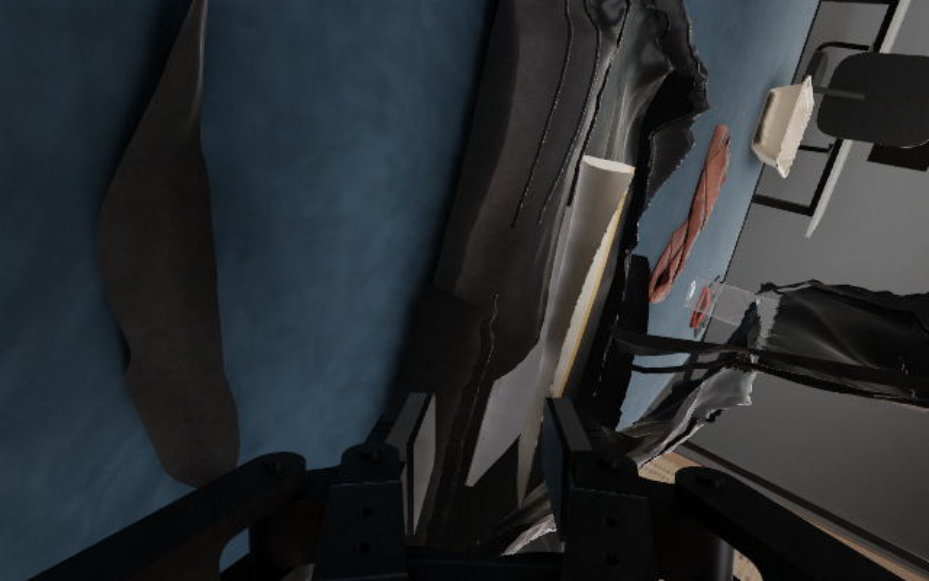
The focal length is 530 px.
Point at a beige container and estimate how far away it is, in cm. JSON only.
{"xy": [788, 122], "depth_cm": 75.0}
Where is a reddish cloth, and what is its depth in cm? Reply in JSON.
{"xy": [681, 240], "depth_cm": 64.1}
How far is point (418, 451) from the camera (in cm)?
12.7
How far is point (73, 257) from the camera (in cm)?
13.7
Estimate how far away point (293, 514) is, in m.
0.104
